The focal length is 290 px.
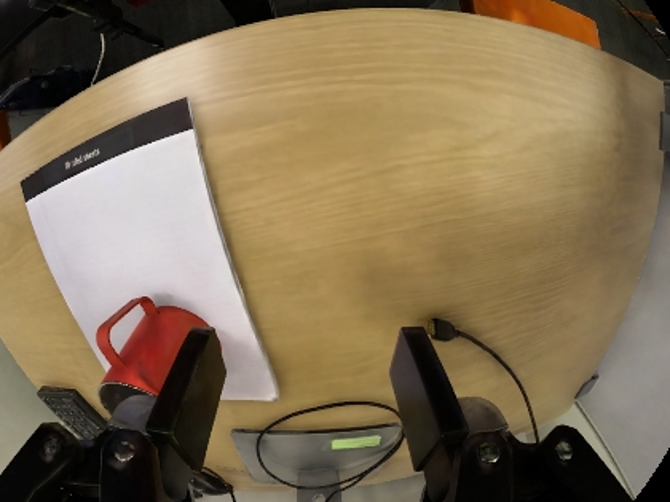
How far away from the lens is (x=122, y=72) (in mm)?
141

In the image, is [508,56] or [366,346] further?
[366,346]

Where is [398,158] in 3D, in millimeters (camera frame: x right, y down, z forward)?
(46, -66, 196)

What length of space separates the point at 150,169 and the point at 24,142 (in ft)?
0.57

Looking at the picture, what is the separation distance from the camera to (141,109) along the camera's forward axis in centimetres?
15.7

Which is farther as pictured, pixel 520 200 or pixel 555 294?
pixel 555 294

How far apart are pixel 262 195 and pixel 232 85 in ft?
0.27

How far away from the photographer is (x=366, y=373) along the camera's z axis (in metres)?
0.29

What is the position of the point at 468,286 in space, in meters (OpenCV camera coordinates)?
(0.128, 0.034, 0.252)

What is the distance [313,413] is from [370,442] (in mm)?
108

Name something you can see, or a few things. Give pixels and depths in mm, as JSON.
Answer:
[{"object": "black keyboard", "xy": [77, 413], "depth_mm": 286}]

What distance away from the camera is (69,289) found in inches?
7.95

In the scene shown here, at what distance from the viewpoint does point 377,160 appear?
0.20 m

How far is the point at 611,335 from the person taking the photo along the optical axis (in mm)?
363

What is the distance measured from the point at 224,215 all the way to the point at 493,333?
1.005 ft

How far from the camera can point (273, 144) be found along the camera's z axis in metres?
0.18

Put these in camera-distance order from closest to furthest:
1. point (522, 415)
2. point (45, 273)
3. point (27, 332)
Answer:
point (45, 273), point (27, 332), point (522, 415)

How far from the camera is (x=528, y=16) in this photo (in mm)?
313
